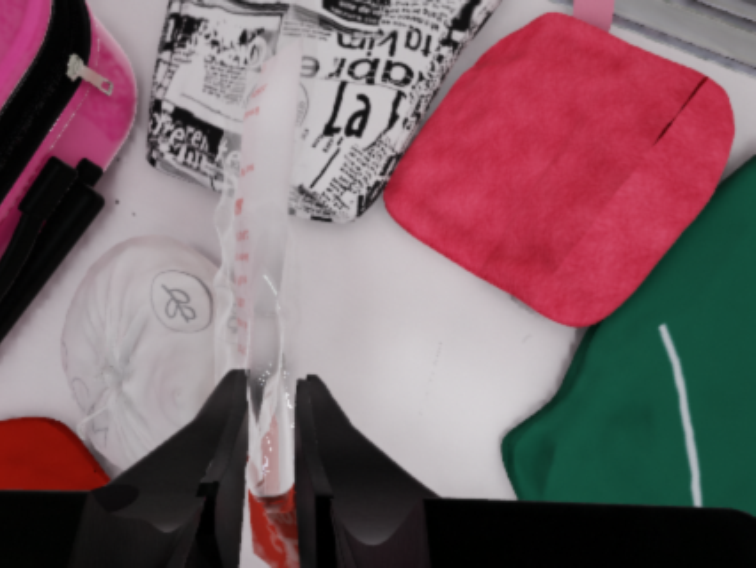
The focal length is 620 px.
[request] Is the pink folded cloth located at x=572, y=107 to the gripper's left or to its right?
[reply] right
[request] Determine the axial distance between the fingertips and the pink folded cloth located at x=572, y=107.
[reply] approximately 10.4 inches
